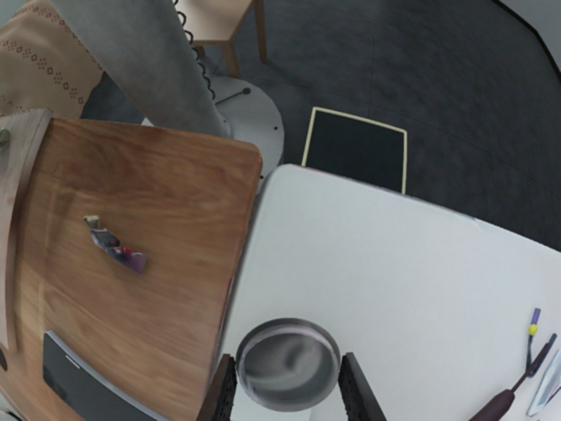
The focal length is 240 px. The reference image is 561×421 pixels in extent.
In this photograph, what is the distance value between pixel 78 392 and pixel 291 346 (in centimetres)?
23.1

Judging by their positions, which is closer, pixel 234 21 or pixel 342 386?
pixel 342 386

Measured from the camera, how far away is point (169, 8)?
0.800 ft

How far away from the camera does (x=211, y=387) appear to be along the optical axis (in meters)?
0.087

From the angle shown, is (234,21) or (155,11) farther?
(234,21)

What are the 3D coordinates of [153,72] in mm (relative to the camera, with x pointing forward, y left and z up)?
(309, 206, 223)

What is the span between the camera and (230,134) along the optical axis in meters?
0.679

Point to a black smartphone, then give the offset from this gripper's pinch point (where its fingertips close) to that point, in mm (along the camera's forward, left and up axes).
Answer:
(90, 386), offset (18, 180, -73)

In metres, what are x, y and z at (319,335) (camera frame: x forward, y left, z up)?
(0.112, -0.020, -0.065)

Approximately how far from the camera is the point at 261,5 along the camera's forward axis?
0.733m

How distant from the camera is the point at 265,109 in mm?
708

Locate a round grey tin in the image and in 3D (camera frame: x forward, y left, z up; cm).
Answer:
[273,357], at (11.5, 0.4, -8.0)

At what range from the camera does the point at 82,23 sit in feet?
0.549

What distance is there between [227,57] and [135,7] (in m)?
0.512

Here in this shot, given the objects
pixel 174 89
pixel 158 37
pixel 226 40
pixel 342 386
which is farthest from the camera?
pixel 226 40

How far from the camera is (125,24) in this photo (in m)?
0.204

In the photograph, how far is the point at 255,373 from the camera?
11.3cm

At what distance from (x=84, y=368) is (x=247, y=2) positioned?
3.238 feet

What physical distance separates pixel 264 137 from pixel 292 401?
2.192 ft
